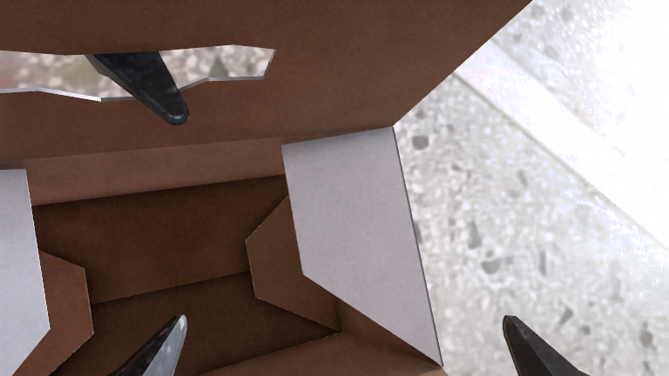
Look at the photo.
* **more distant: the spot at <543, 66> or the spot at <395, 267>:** the spot at <543, 66>
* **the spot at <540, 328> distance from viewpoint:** 51.8 centimetres
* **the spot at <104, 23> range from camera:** 13.2 centimetres
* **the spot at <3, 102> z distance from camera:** 15.7 centimetres
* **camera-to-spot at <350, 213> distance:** 26.8 centimetres
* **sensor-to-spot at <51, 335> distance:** 30.8 centimetres
